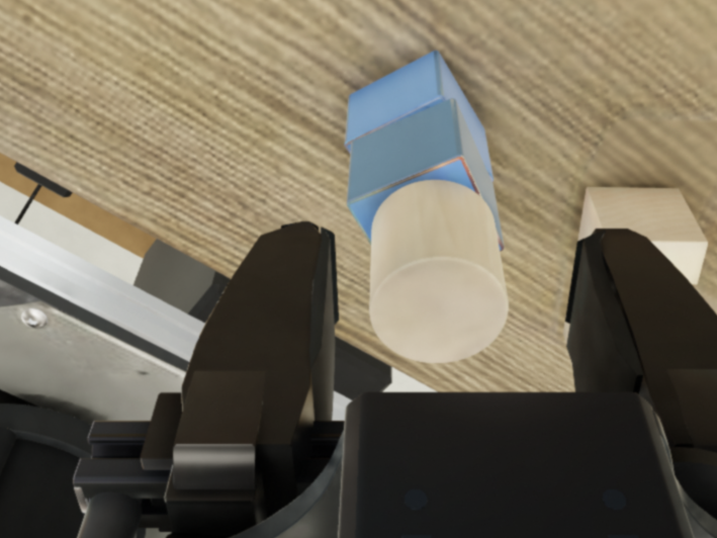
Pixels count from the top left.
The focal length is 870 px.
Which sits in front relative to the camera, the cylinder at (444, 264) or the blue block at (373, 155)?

The cylinder

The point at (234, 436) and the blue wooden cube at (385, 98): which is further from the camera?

The blue wooden cube at (385, 98)

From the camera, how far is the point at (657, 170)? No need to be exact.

0.26 metres

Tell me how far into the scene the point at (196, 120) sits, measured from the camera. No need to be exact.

0.26 metres

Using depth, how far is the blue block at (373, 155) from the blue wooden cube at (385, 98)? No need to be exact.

0.03 metres

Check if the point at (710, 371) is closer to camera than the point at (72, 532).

Yes

